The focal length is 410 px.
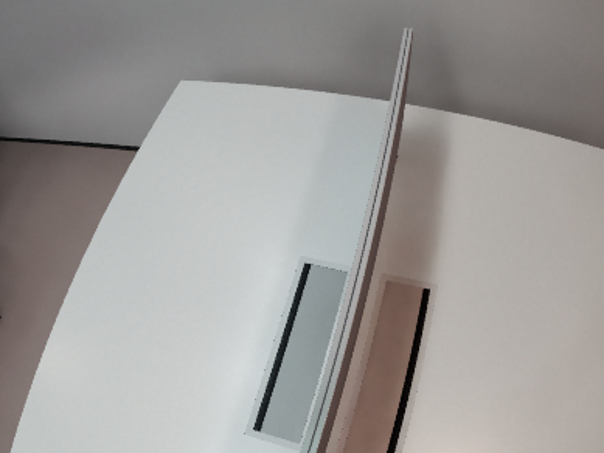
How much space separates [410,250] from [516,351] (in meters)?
0.319

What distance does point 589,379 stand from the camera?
26.49 inches

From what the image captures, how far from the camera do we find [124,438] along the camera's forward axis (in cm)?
72.7

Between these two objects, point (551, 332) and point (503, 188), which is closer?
point (551, 332)

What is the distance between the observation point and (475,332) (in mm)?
762

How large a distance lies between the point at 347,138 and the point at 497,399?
2.346 feet

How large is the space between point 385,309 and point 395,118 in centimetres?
39.7

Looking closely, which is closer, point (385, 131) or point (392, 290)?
point (385, 131)

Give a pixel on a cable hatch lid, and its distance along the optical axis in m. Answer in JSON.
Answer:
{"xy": [311, 357], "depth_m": 0.780}

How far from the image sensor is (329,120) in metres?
1.064

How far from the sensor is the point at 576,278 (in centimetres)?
78.1

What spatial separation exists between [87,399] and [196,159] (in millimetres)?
669

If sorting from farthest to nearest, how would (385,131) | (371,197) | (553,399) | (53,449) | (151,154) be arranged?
(151,154) > (53,449) > (553,399) > (385,131) > (371,197)

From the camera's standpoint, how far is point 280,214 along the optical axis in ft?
3.090

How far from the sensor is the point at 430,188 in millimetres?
932

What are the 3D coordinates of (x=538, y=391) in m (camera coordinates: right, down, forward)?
(0.482, 0.336, 0.683)

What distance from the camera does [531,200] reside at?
0.886 metres

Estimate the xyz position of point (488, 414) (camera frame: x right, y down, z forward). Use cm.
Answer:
(36.7, 36.9, 68.0)
